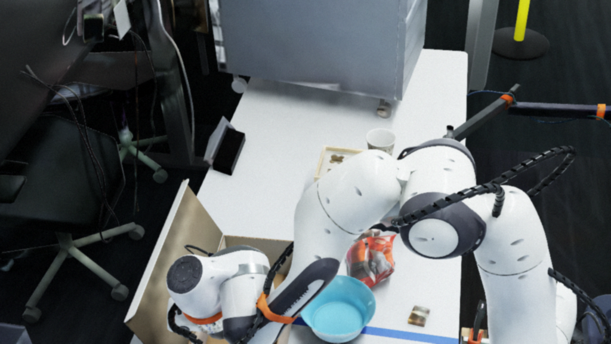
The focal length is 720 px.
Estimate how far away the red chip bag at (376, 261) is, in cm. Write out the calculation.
Actual span ≈ 11.7 cm
Edge pixels: (347, 264), (393, 260)
Apparent span = √((393 - 347)² + (264 - 260)²) = 46 px
Depth = focal length · actual span / apparent span = 720 · 11.7 / 46 = 183.1 cm
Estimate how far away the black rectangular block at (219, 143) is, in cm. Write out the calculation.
Actual span ≈ 11.1 cm
Edge pixels: (208, 139), (241, 151)
Apparent span = √((241 - 208)² + (151 - 139)²) = 35 px
Depth = focal length · actual span / apparent span = 720 · 11.1 / 35 = 228.3 cm
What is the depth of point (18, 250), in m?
2.86
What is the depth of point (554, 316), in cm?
110.6
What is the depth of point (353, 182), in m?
1.05
